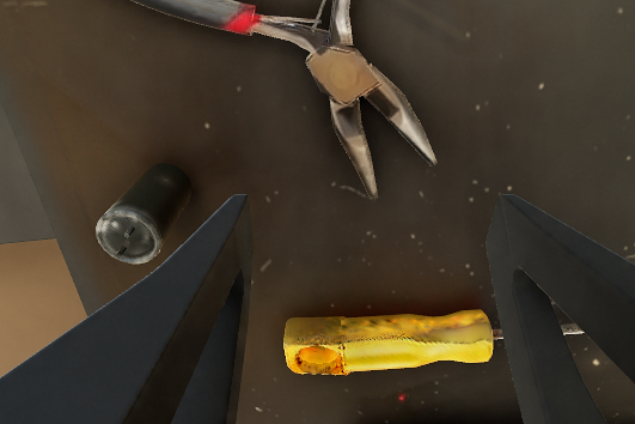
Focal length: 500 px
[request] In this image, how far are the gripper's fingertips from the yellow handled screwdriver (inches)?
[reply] 2.6 inches.
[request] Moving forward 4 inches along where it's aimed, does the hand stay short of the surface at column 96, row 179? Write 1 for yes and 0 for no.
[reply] 0
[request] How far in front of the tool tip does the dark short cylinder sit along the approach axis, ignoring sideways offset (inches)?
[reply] 0.3 inches.
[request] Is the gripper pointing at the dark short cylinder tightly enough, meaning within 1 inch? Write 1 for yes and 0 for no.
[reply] 0
